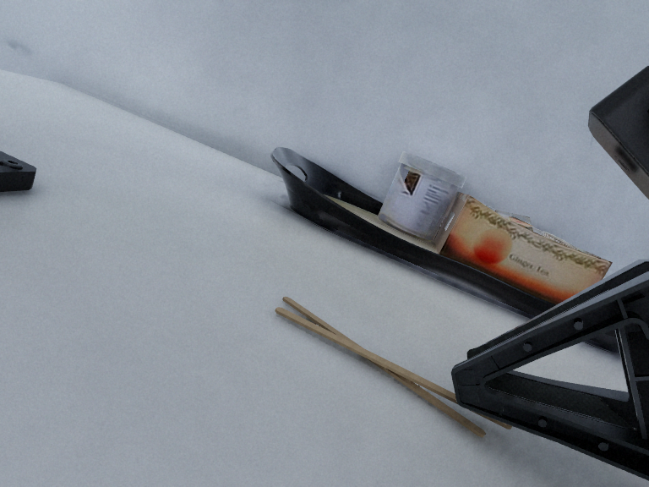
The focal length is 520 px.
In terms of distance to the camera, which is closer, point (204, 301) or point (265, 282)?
point (204, 301)

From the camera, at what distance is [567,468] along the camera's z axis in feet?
0.68

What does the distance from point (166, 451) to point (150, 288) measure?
95 mm

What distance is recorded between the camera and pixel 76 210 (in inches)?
10.15

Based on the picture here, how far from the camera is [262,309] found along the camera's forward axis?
23.5 centimetres

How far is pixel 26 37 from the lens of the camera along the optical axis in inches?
30.19

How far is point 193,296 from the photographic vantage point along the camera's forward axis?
217 millimetres

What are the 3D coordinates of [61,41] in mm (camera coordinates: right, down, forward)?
(-395, -304, 762)

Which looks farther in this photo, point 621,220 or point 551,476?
point 621,220

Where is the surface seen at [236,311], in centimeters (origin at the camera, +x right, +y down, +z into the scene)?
(-3.8, 2.9, 22.0)

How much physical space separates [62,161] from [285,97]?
448 mm

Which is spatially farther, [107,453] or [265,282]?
[265,282]

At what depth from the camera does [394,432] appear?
17.8 cm

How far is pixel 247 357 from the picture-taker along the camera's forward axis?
0.607ft

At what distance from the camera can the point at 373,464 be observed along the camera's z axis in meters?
0.15

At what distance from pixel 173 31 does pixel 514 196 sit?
21.28 inches

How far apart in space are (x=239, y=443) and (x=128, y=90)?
2.425 ft

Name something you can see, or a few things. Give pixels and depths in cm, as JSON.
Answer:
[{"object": "white jar", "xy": [411, 197], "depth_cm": 66.1}]
